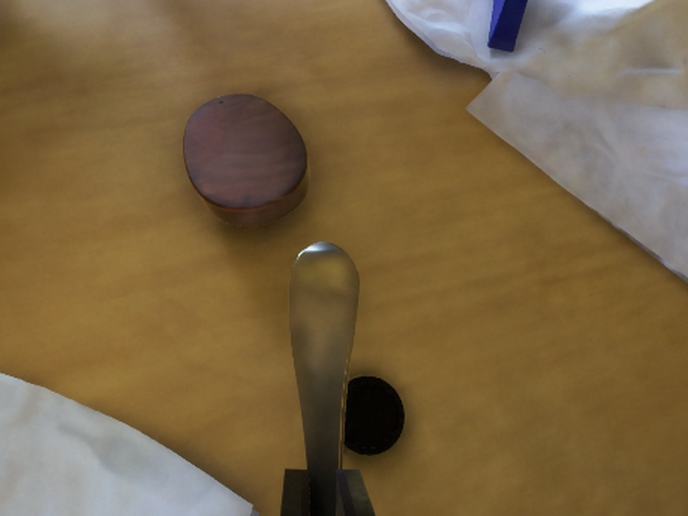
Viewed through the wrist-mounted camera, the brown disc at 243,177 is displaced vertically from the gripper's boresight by 11.0 centimetres up.
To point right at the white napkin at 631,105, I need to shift 18.6 centimetres right and 16.9 centimetres up.
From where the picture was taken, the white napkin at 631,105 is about 22.8 centimetres away.
